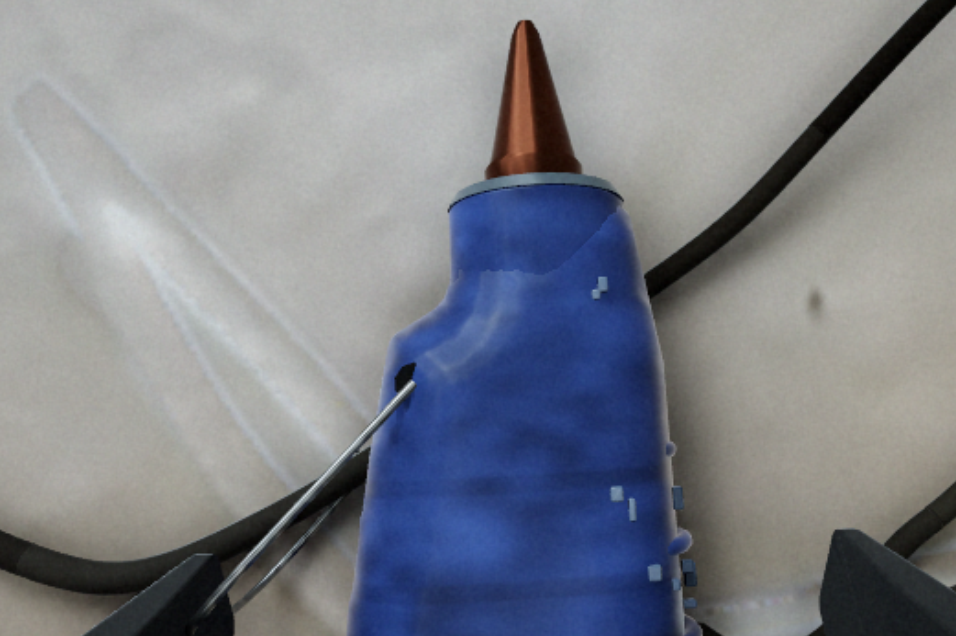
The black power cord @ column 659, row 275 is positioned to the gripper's right.
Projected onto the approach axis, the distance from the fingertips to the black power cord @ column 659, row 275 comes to 0.04 m.
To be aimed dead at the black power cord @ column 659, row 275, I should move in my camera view up.
